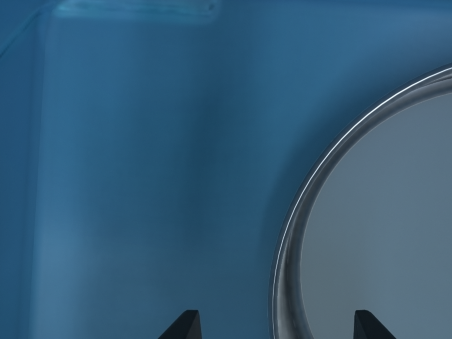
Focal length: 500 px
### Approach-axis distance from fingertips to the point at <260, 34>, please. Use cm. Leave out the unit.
9.4

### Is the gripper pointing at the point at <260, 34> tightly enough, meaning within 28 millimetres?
no

